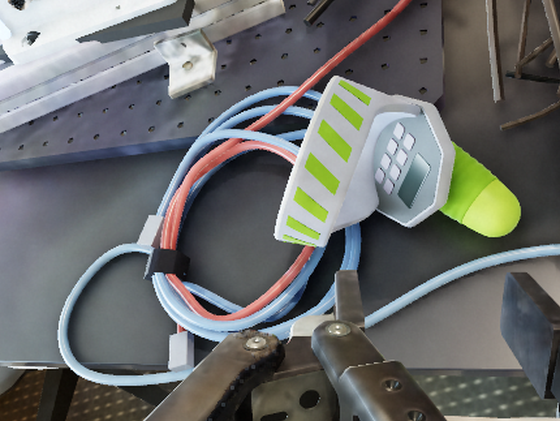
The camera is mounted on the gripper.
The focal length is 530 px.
Input: Is distance camera to the spot at pixel <48, 200> smaller than 90 centimetres?
A: No
B: Yes
Output: B: Yes
Input: Ranking the spot at pixel <235, 1> and the handheld gadget near <367, 167> by distance from the camera, which comes out farther?
A: the handheld gadget near <367, 167>
B: the spot at pixel <235, 1>
Output: B: the spot at pixel <235, 1>
Input: I need to know which is nearer the camera, the spot at pixel <57, 325> or the spot at pixel <367, 192>.
A: the spot at pixel <367, 192>
B: the spot at pixel <57, 325>
Output: A: the spot at pixel <367, 192>
Input: Judging from the image, how far is the handheld gadget near <367, 167> from the spot at pixel <57, 325>?
A: 23 centimetres
B: 14 centimetres
C: 40 centimetres
Output: A: 23 centimetres
Input: Depth reading at the spot at pixel <158, 275>?
A: 69 centimetres
B: 33 centimetres
Output: B: 33 centimetres
Input: Give an estimate of the distance between the spot at pixel <259, 392> and the spot at pixel <206, 222>.
A: 49 centimetres
B: 13 centimetres
C: 94 centimetres
D: 25 centimetres
Output: D: 25 centimetres
Input: Is the spot at pixel <259, 392> or is the spot at pixel <206, 222> the farther one from the camera?
A: the spot at pixel <206, 222>
B: the spot at pixel <259, 392>
Output: A: the spot at pixel <206, 222>
